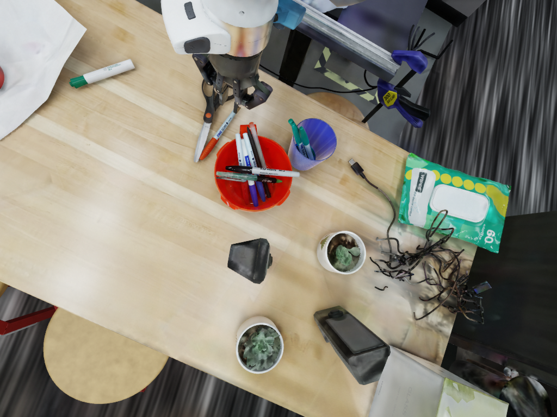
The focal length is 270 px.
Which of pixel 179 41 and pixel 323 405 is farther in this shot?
pixel 323 405

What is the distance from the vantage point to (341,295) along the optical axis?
553mm

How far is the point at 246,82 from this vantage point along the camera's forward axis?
1.394 feet

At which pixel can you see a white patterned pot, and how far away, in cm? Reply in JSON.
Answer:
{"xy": [348, 250], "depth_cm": 52.5}

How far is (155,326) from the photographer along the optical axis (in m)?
0.49

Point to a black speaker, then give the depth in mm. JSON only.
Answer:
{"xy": [348, 344], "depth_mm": 399}

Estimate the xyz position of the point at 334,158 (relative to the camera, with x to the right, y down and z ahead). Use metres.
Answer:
(0.123, -0.110, 0.597)

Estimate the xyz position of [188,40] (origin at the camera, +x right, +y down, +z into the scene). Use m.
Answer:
(-0.103, -0.191, 0.311)

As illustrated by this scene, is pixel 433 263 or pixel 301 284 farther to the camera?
pixel 433 263

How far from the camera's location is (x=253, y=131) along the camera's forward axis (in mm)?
473

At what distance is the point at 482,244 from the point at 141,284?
70.4 centimetres

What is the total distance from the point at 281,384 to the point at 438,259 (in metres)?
0.41

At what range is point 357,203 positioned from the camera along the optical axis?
59.0cm

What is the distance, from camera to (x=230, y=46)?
32.9cm

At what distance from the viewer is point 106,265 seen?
48.9 cm

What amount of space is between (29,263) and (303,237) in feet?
1.60

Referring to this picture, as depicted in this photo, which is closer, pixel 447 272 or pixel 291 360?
pixel 291 360

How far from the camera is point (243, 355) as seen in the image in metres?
0.45

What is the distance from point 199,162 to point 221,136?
70mm
